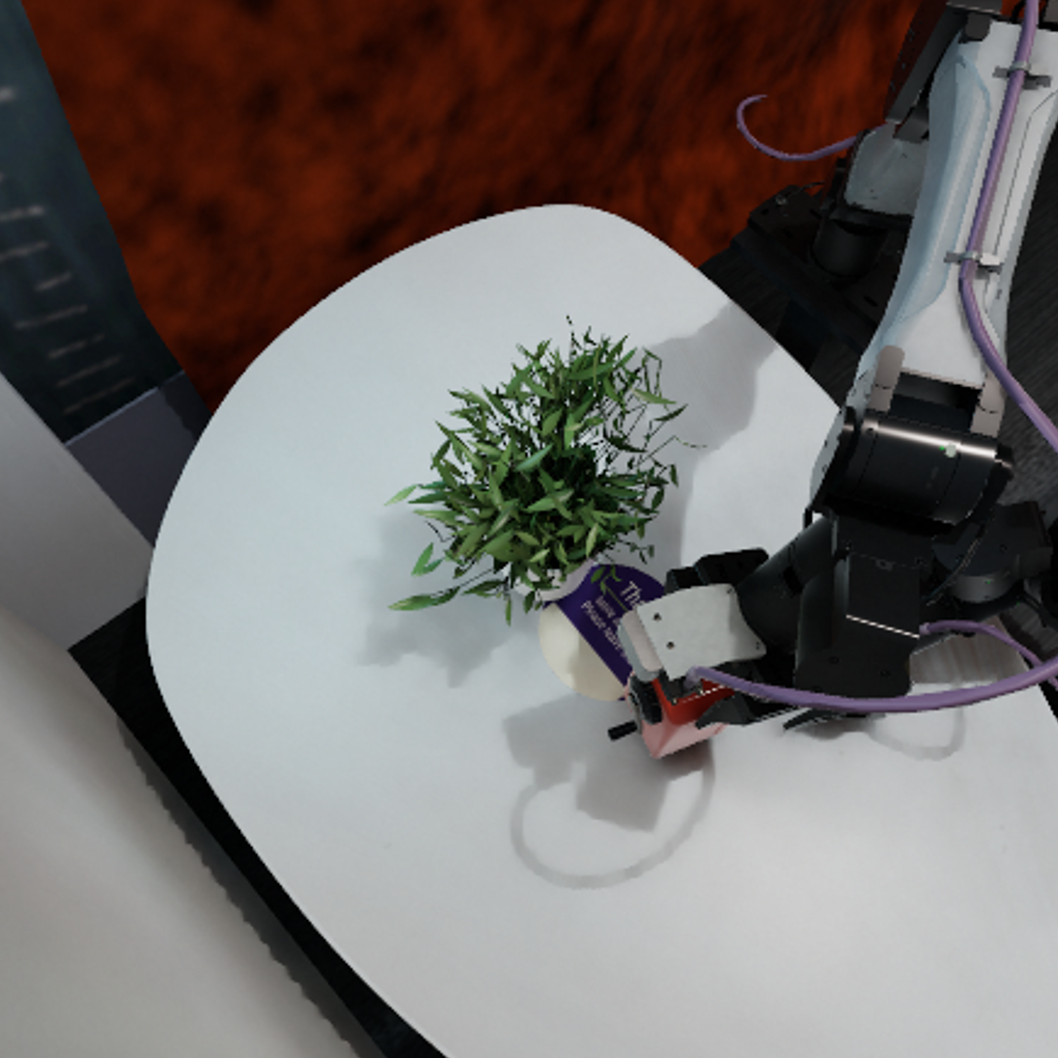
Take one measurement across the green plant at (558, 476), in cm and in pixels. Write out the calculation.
Real span ≈ 13.8 cm
Edge pixels: (470, 428), (644, 524)
Span in the image = sqrt((644 - 470)^2 + (524 - 428)^2) = 199 px
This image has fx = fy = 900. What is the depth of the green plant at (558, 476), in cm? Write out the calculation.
Depth = focal length * real span / span in the image = 900 * 13.8 / 199 = 62.4 cm
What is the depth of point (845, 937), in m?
0.69
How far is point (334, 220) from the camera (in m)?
0.88
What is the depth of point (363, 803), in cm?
72.7
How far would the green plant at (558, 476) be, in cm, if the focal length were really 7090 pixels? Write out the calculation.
Depth = focal length * real span / span in the image = 7090 * 13.8 / 199 = 491.7 cm
